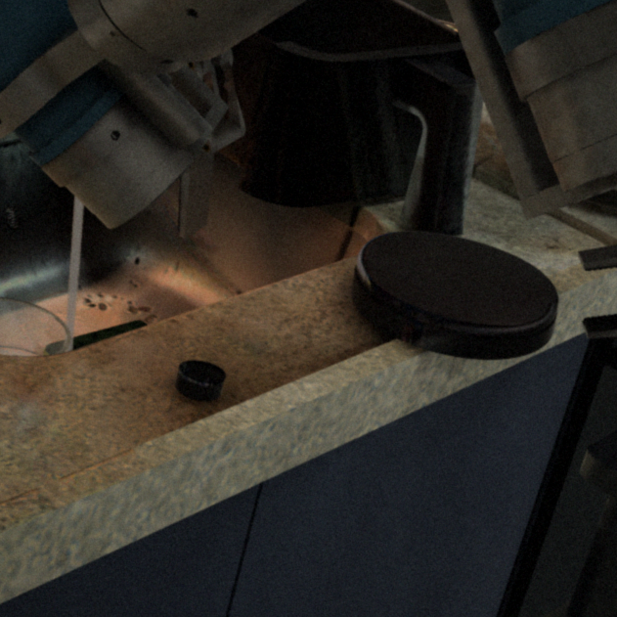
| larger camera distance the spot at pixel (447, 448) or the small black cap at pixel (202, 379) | the spot at pixel (447, 448) |
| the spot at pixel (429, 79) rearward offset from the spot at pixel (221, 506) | 0.20 m |
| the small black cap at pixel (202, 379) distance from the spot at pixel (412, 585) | 0.42 m |
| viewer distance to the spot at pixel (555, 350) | 1.54 m |
